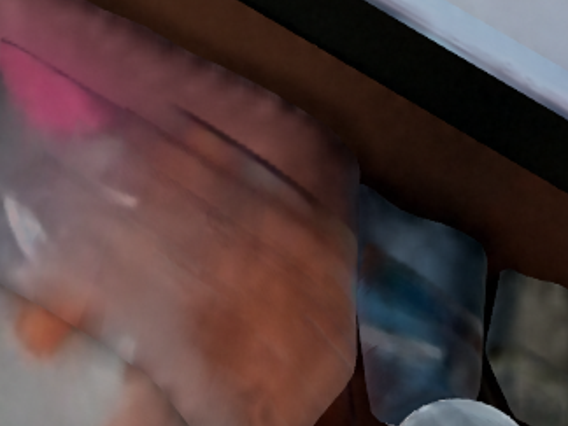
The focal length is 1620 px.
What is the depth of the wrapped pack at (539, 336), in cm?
88.4
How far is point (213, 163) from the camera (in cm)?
82.0
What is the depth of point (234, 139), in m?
0.83
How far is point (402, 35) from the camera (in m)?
0.99
